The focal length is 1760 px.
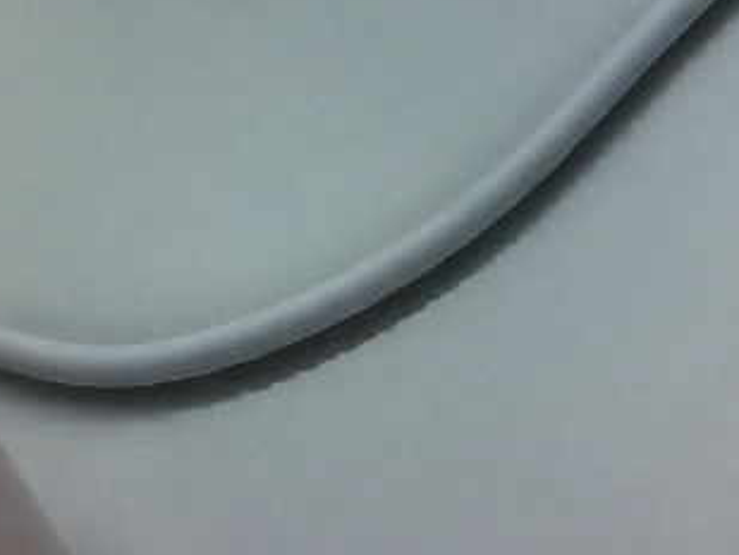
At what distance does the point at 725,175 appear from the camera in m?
0.32

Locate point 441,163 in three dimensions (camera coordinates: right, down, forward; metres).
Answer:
(0.013, -0.021, 0.326)

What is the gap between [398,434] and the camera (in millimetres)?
295

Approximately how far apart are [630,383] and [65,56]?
0.14 metres

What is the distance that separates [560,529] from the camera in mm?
282

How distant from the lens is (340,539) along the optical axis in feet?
0.94

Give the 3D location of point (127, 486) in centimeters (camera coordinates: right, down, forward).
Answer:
(-4.1, 3.5, 29.7)

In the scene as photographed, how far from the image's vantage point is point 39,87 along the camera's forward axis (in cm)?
35.1

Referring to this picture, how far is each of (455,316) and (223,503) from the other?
0.169 ft

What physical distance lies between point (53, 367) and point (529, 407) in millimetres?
82

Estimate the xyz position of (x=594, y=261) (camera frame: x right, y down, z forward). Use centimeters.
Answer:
(3.9, -0.3, 30.9)

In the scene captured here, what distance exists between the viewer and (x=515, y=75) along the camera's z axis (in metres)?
0.34

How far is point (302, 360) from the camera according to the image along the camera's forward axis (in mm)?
306

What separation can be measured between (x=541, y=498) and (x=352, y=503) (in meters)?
0.03

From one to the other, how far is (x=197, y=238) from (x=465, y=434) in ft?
0.21

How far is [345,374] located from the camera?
303 mm

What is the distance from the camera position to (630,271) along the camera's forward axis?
0.31m

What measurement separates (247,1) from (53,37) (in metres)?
0.04
